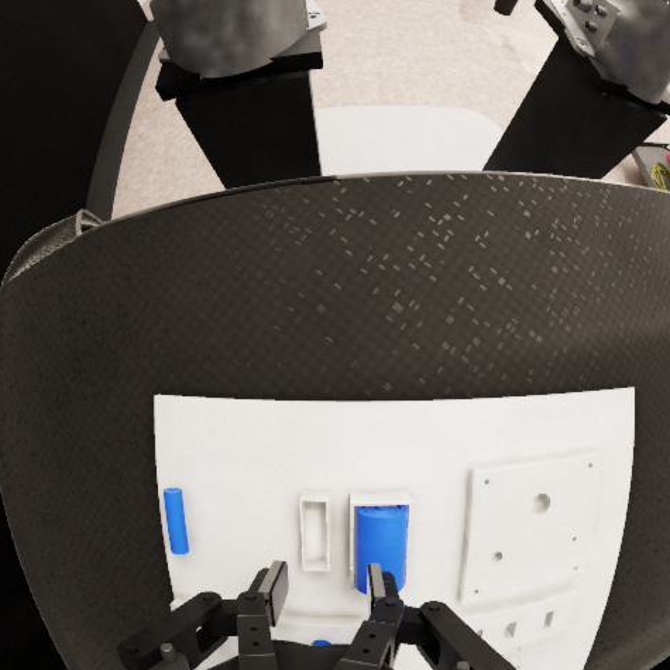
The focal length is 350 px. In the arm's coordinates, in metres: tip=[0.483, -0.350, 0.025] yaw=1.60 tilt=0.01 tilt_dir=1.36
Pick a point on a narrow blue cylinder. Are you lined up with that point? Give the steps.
Narrow blue cylinder: at (182, 543)
Going straight down, the gripper lands at: (331, 539)
Error right in the image ≈ -0.106 m
Error up in the image ≈ -0.011 m
Image right, in the arm's axes = (cos(yaw), sin(yaw)) = (cos(1.60), sin(1.60)) = (-0.029, 1.000)
Image up, in the arm's axes = (-sin(yaw), cos(yaw)) = (-1.000, -0.029)
Move = error right × image right + error up × image up = -0.106 × (-0.029, 1.000) + (-0.011) × (-1.000, -0.029) = (0.014, -0.106) m
New position = tip + move = (0.483, -0.350) + (0.014, -0.106) = (0.497, -0.456) m
Distance to move = √(0.014² + (-0.106)²) = 0.107 m
Lined up (within 0.02 m)? 0.107 ≥ 0.02, so no
